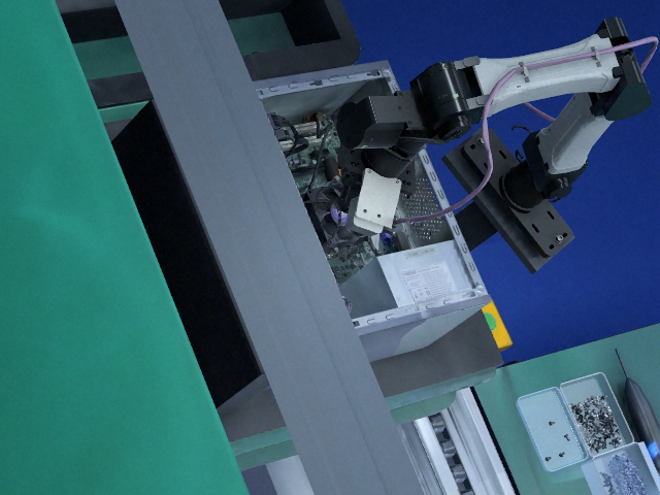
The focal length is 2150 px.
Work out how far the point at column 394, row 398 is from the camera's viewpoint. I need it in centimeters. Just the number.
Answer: 285
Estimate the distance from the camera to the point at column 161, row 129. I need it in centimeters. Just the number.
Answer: 262
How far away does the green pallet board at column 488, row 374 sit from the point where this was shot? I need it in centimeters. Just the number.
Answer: 294
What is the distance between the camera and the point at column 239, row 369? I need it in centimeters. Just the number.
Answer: 258
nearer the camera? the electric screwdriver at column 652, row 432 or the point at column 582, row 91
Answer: point at column 582, row 91
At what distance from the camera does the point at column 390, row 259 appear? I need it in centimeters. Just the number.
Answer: 272
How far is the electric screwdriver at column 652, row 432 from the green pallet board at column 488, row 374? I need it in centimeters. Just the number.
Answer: 34
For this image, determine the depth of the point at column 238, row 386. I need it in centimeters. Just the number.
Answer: 259
